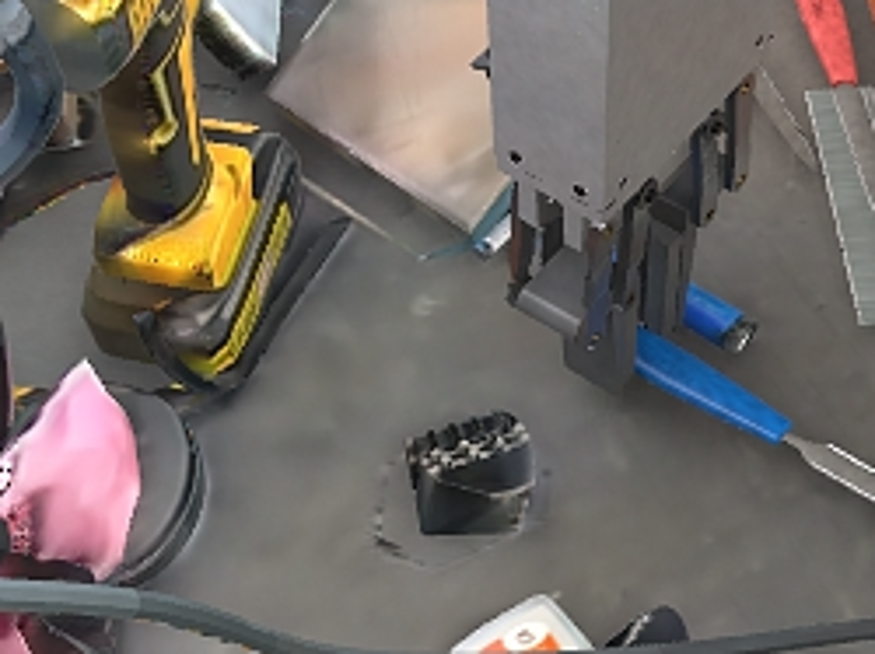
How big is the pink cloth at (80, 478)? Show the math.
Physical span ≈ 5.1 cm
Endpoints: (17, 431), (132, 517)
Apparent span = √((132 − 17)² + (517 − 431)²) = 144 px
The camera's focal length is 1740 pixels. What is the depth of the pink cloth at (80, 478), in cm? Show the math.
Depth = focal length × physical span / apparent span = 1740 × 5.1 / 144 = 61.6 cm
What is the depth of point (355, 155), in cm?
71.8
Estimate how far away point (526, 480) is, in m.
0.60
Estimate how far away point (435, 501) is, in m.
0.61
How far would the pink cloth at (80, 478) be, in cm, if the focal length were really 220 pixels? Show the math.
Depth = focal length × physical span / apparent span = 220 × 5.1 / 144 = 7.8 cm
